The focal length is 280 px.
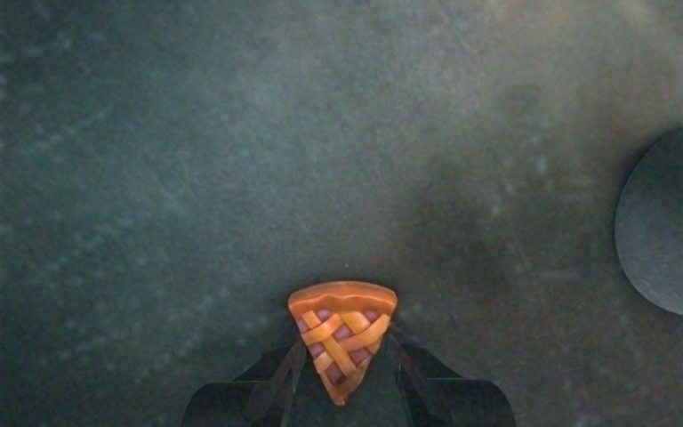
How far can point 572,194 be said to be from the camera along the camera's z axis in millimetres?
169

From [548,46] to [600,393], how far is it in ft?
0.715

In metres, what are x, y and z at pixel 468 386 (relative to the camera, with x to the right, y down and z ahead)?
(0.041, 0.055, 0.091)

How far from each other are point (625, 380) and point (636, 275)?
0.241 feet

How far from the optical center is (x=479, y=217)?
0.171 meters

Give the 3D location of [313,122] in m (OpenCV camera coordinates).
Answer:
(-0.016, -0.053, 0.165)

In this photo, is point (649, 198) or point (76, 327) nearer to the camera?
point (649, 198)

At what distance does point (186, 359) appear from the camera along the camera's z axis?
181 millimetres

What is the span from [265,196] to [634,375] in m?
0.260

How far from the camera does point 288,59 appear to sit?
0.161m

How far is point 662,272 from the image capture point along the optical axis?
5.95 inches

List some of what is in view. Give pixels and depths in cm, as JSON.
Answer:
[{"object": "pie slice", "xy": [344, 335], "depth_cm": 15.1}]

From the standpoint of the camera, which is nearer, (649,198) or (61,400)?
(649,198)

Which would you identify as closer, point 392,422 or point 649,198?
point 649,198

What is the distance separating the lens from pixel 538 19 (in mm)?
158

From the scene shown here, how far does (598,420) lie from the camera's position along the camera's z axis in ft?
0.609

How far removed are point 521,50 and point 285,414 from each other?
0.223 m

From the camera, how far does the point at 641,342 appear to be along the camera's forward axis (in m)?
0.180
